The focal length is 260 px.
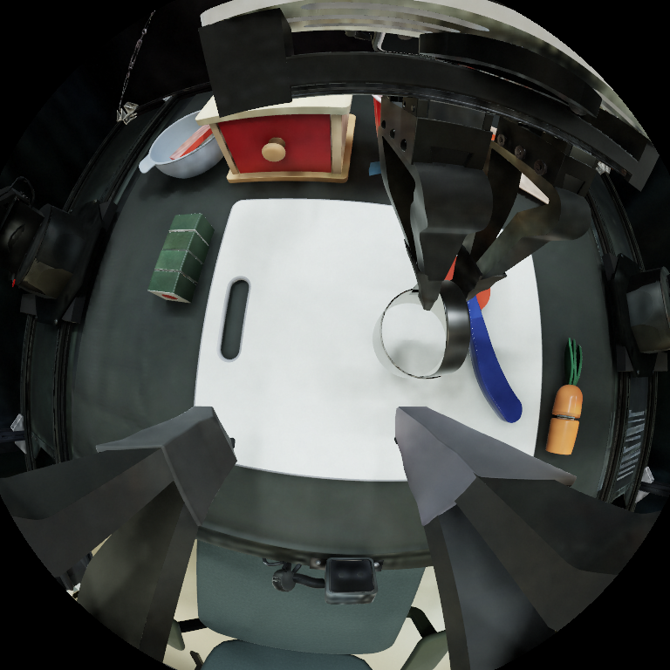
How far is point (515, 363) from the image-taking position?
22.0cm

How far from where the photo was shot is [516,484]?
25 mm

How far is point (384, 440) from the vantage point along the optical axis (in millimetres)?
210

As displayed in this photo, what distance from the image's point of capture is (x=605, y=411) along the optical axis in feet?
0.698

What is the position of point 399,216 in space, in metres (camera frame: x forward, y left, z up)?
(0.090, -0.025, 0.046)

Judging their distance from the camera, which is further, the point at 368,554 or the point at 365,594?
the point at 368,554

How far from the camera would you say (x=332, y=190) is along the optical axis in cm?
25.8

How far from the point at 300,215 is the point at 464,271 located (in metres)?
0.194

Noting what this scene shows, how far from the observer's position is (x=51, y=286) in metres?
0.191

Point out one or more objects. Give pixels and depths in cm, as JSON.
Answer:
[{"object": "orange toy carrot", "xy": [565, 394], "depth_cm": 19.5}, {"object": "green block", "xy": [182, 285], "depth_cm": 21.4}, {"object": "metal cylinder", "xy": [458, 323], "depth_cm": 10.2}]

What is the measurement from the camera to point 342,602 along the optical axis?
144 millimetres

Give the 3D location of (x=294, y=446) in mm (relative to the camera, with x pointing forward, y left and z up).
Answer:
(209, 36, -98)

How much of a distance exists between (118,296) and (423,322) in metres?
0.360

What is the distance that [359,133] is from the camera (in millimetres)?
277

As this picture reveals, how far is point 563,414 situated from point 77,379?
0.610m

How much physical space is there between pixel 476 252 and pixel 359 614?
0.663 metres

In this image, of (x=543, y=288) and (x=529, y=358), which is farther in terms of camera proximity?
(x=543, y=288)

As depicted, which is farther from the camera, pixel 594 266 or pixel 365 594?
pixel 594 266
